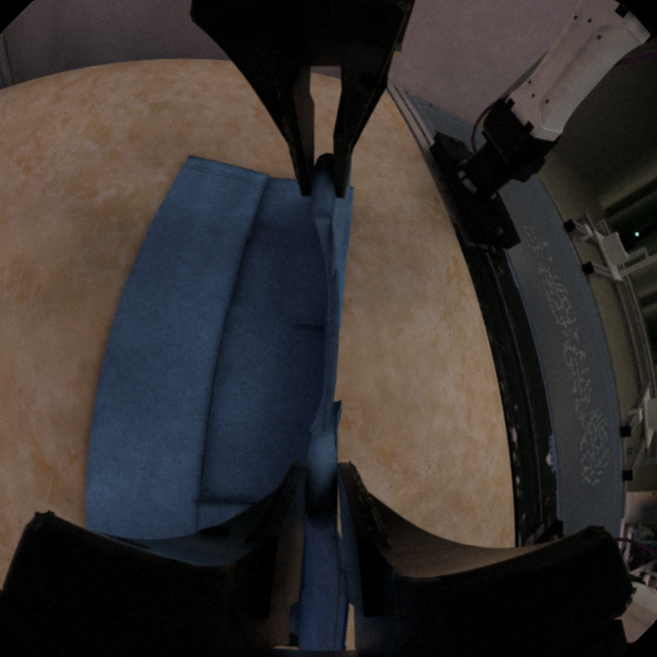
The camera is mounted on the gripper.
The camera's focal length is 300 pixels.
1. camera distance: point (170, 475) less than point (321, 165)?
No.
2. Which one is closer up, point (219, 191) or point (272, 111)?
point (272, 111)
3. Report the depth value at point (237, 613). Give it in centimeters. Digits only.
3.0
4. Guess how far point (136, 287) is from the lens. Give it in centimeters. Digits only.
19.6
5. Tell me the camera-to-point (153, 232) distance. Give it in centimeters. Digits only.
21.2
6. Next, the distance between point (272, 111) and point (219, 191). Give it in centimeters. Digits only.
16.5
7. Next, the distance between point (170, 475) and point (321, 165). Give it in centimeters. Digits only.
21.4
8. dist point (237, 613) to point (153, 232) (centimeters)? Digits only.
25.4
